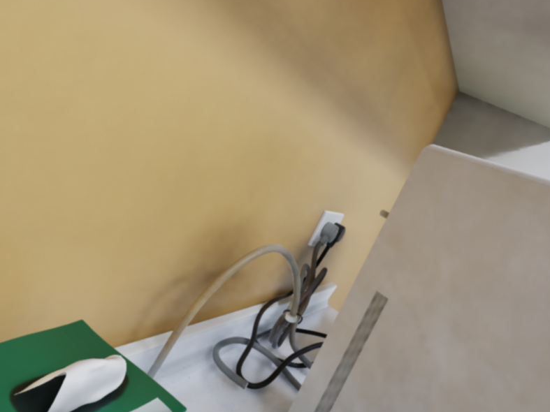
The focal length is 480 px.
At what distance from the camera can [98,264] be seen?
42.0 cm

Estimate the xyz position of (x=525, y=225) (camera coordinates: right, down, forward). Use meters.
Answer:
(0.206, 0.015, 0.426)

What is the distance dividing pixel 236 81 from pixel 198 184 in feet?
0.380

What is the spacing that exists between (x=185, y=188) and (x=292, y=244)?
15.77 inches

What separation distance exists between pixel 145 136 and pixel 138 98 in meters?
0.039

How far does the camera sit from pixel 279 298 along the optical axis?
2.794ft

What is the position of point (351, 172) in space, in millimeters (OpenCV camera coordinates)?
(146, -68, 954)

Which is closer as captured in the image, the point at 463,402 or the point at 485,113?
the point at 463,402

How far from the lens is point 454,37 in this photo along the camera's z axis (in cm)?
109.2

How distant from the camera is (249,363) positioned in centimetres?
72.5

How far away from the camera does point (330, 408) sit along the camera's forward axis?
52.8 centimetres

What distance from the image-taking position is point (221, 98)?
0.459m

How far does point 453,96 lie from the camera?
1.497m

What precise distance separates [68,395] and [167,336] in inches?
11.68

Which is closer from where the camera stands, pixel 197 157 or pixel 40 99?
pixel 40 99

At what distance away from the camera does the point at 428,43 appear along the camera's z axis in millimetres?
992
